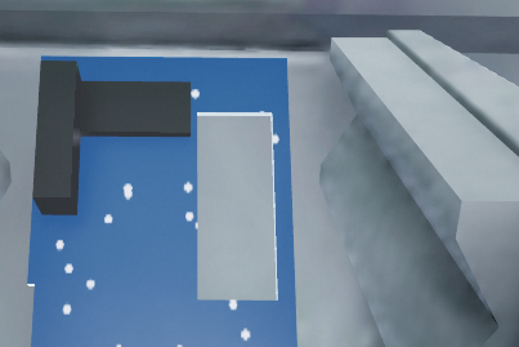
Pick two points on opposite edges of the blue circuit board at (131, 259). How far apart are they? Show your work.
Real span ≈ 3.7 cm
Endpoints: (28, 259), (294, 259)
Span in the image = 294 - 28 = 266 px
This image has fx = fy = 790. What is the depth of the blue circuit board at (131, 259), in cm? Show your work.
Distance from the camera = focal length * real span / span in the image = 790 * 3.7 / 266 = 11.0 cm
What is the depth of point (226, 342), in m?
0.106
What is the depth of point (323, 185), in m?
0.111
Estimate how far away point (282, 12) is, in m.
0.112
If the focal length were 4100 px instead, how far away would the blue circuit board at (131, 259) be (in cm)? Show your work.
Distance from the camera = focal length * real span / span in the image = 4100 * 3.7 / 266 = 57.0 cm
